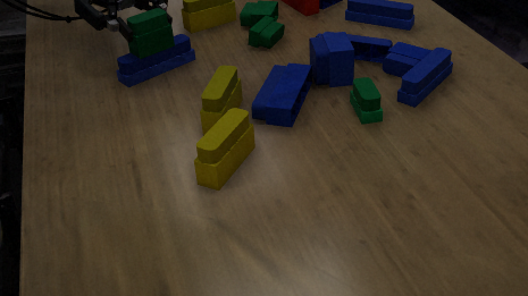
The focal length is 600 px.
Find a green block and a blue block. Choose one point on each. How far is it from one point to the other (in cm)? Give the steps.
Green block: pixel (157, 27), depth ≈ 92.1 cm
Blue block: pixel (328, 48), depth ≈ 89.8 cm
Offset across the image ≈ 26.7 cm
Depth offset = 92.1 − 89.8 = 2.3 cm
Total distance = √(offset across the image² + depth offset²) = √(26.7² + 2.3²) = 26.8 cm
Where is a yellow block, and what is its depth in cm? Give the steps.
Location: (220, 143)
Opposite edges: (196, 181), (248, 118)
Apparent size = √((248 − 196)² + (181 − 118)²) = 82 px
Physical size ≈ 10.1 cm
Distance from the camera = focal length × physical size / apparent size = 600 × 10.1 / 82 = 73.9 cm
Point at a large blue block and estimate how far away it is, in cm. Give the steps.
Location: (277, 94)
Opposite edges: (263, 83), (304, 101)
Apparent size = √((304 − 263)² + (101 − 83)²) = 45 px
Physical size ≈ 6.7 cm
Distance from the camera = focal length × physical size / apparent size = 600 × 6.7 / 45 = 89.3 cm
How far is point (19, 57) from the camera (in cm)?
208.9
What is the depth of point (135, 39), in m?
0.90
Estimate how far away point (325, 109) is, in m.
0.87
